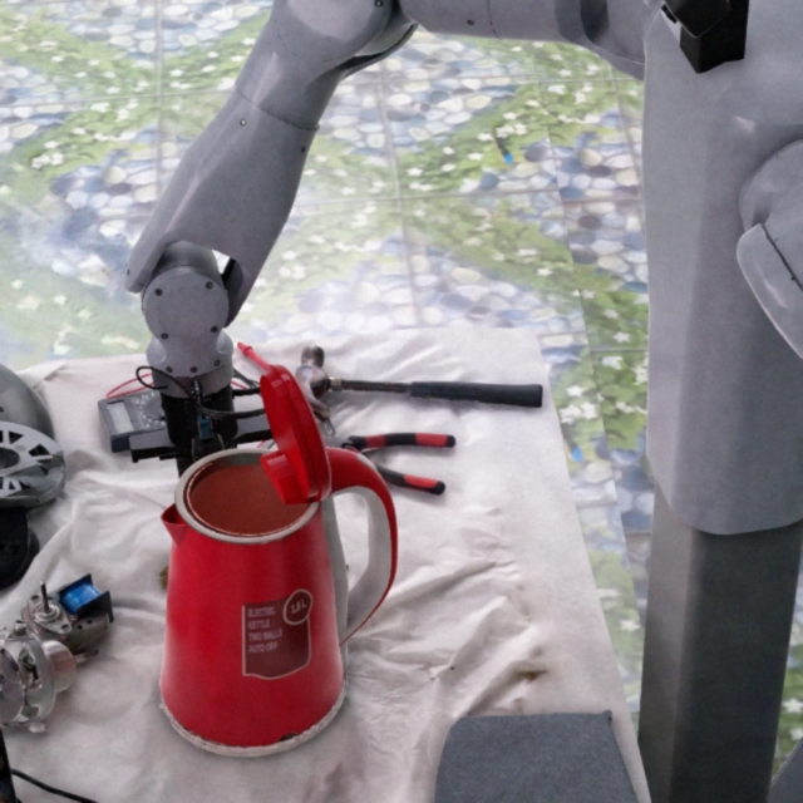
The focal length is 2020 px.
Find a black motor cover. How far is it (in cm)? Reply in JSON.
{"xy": [14, 518], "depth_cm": 198.9}
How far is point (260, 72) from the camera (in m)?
1.749
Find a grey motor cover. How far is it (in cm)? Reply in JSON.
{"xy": [44, 483], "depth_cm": 202.8}
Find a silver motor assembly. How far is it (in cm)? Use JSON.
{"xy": [25, 679], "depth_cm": 179.4}
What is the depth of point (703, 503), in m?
1.636
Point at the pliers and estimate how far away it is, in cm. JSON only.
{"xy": [429, 439], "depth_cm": 208.7}
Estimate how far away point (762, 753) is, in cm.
186.0
